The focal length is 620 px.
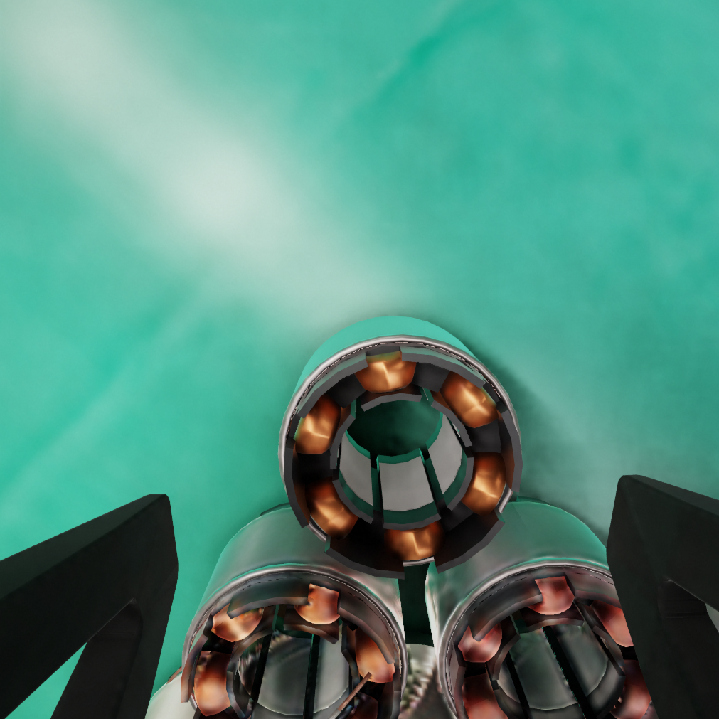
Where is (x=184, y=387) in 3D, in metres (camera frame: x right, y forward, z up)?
(-0.041, 0.145, -0.007)

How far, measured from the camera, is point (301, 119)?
134mm

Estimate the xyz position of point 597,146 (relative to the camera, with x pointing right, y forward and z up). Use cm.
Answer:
(5.2, 13.5, 4.7)

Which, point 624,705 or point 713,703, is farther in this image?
point 624,705

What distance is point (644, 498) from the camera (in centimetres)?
7.7

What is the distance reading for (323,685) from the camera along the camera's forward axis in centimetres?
13.1

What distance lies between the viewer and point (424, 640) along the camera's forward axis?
155 millimetres

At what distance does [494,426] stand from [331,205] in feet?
0.199

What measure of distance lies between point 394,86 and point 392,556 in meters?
0.097

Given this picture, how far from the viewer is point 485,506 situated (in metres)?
0.110

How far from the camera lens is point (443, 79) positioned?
0.132 metres

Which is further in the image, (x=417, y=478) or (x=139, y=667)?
(x=417, y=478)

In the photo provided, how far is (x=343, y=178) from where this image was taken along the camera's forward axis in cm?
13.6

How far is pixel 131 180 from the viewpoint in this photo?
13.6cm

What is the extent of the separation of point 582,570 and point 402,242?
77mm

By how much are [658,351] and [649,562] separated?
0.265 ft
